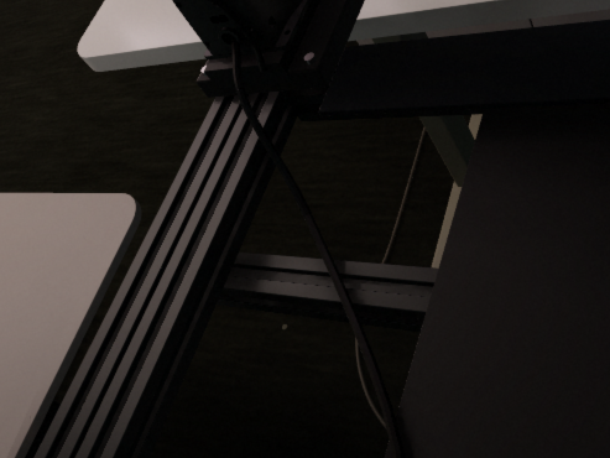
Tell me the distance from the camera to the spot at (370, 168). Give it in meters.
About 1.63 metres.
By what amount is the spot at (241, 337) deeper than the spot at (439, 411) in meters?
About 1.12 metres.
depth of the spot at (180, 421)
Give it in meters.
About 1.50 metres.
